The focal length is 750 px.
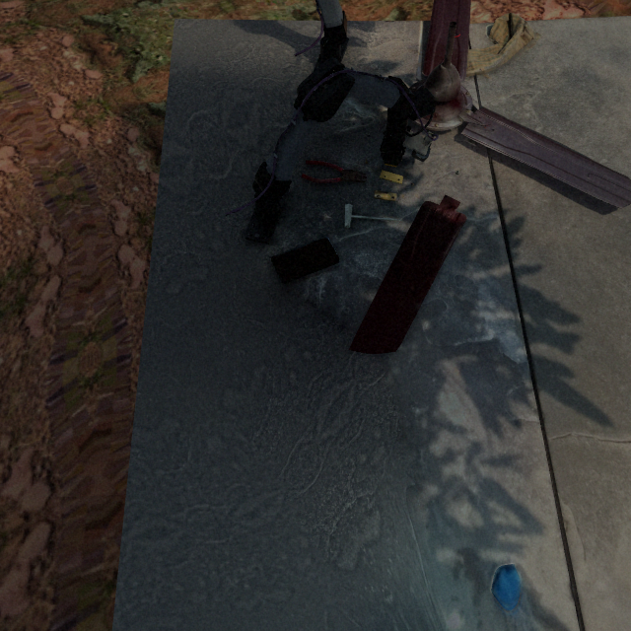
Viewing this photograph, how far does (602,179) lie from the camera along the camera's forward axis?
2.00 meters

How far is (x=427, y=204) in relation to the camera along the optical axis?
2.05 m

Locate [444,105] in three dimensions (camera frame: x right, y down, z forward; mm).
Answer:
(368, -602, 2139)

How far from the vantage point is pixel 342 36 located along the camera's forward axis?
221.6cm

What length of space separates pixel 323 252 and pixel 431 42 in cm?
83.7

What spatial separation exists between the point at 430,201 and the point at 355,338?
47.7 centimetres

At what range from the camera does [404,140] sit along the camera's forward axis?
2034 millimetres

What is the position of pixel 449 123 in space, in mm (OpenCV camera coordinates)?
(383, -550, 2145)

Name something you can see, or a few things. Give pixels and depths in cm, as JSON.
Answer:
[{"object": "black phone", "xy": [321, 253], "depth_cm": 197.4}, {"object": "pliers", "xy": [358, 178], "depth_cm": 209.9}, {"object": "loose maroon fan blade", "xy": [395, 294], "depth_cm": 191.4}]

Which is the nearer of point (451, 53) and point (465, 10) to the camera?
point (451, 53)

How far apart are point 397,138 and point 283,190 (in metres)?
0.35

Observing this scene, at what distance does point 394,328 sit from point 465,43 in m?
1.03

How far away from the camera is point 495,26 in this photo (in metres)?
2.36

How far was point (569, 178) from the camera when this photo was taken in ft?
6.60

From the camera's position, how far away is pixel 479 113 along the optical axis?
2152 mm

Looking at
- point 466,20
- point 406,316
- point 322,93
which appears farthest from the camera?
point 466,20

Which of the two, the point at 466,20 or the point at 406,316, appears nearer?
the point at 406,316

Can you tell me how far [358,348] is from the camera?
1840 mm
